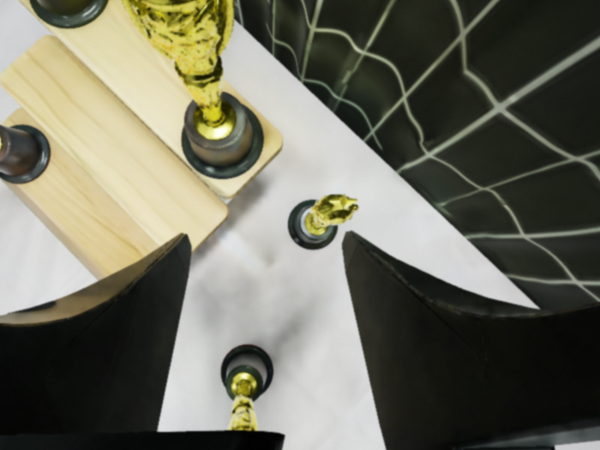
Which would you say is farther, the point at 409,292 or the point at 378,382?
the point at 378,382

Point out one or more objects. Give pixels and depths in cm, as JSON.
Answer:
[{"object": "gold trophy", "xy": [332, 209], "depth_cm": 22.0}]

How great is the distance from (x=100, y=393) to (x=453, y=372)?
7.5 centimetres

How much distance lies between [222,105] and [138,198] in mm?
110

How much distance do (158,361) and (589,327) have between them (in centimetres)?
11.0

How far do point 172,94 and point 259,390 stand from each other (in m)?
0.247

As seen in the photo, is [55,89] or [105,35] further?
[55,89]

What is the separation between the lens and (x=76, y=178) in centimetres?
27.4

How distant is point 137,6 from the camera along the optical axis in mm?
91

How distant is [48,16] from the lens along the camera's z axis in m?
0.198

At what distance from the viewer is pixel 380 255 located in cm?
11.5

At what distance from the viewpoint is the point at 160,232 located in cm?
24.1

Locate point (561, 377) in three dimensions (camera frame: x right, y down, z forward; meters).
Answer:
(0.033, 0.019, 0.047)

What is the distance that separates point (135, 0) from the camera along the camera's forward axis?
9.1cm

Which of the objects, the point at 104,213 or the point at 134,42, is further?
the point at 104,213

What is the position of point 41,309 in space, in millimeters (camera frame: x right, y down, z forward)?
(-54, 17, 70)

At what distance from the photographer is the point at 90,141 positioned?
0.789ft

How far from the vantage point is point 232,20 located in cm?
10.7
